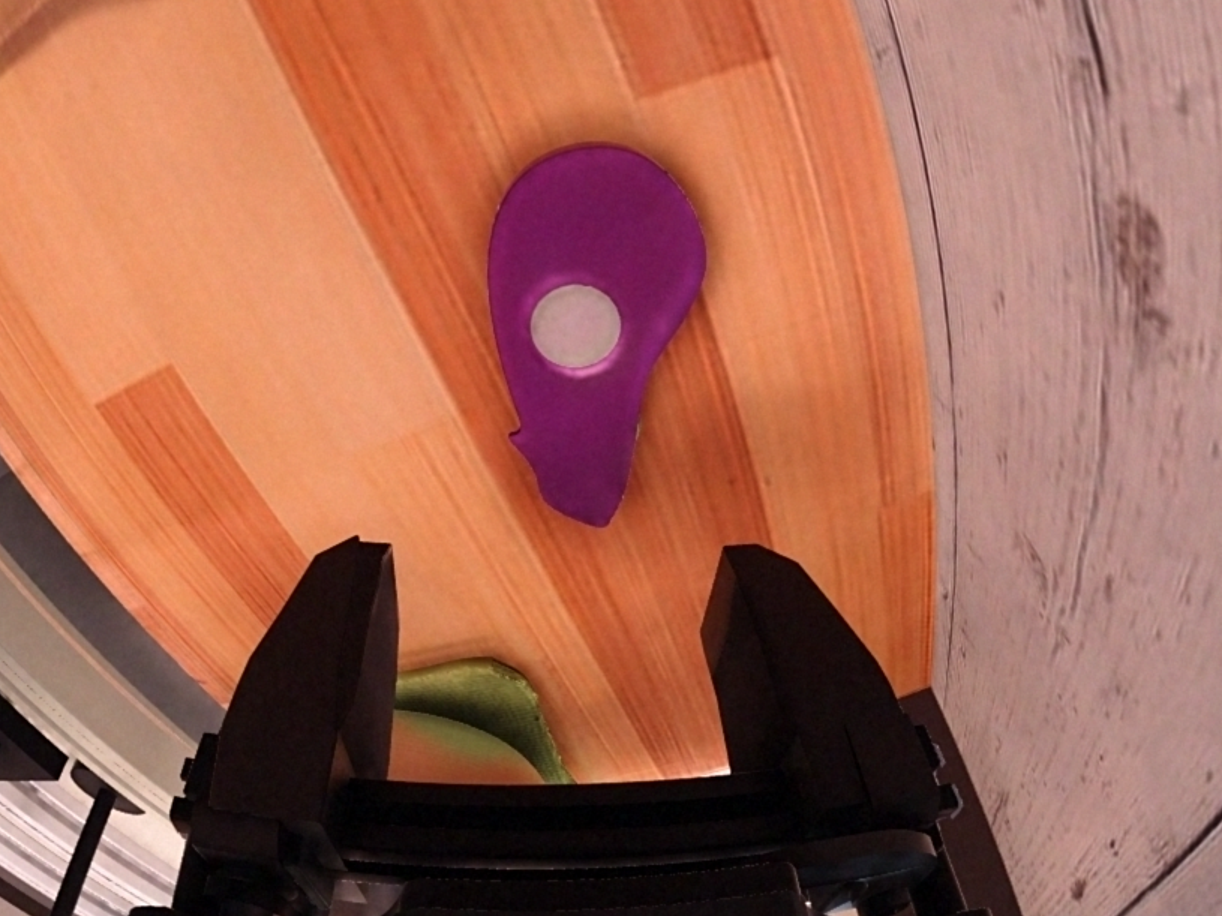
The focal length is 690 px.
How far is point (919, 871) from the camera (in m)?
0.057
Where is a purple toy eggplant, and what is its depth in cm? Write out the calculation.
Pixel: (578, 341)
Edge pixels: (487, 290), (661, 354)
Size in the image = √((661 - 487)² + (354 - 290)²) = 185 px
True size ≈ 3.7 cm
Depth = focal length · true size / size in the image = 690 · 3.7 / 185 = 13.8 cm
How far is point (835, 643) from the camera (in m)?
0.081
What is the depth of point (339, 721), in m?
0.072
